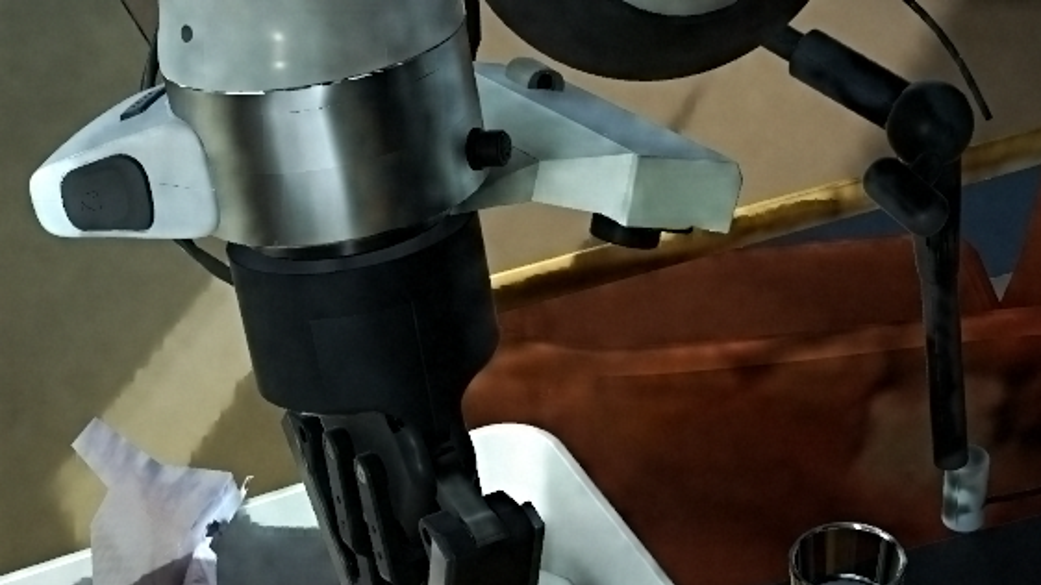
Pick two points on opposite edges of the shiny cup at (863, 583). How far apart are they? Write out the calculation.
Physical size ≈ 5.3 cm
Endpoints: (791, 583), (902, 583)
Apparent size = 902 − 791 = 111 px
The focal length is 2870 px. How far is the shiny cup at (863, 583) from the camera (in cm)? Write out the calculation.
Depth = focal length × physical size / apparent size = 2870 × 5.3 / 111 = 137.0 cm
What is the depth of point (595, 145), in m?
0.83
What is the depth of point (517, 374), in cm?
158.2
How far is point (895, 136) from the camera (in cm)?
132.5
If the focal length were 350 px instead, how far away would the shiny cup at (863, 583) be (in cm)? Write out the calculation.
Depth = focal length × physical size / apparent size = 350 × 5.3 / 111 = 16.7 cm
